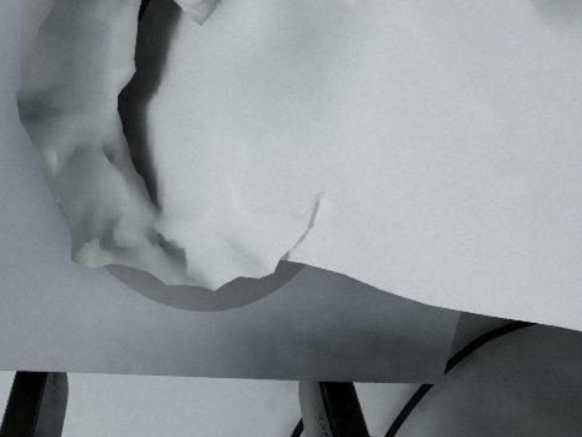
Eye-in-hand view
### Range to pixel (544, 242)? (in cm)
5.7 cm.

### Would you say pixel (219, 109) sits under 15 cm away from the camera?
Yes

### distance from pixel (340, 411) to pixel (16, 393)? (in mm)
It's about 66 mm.

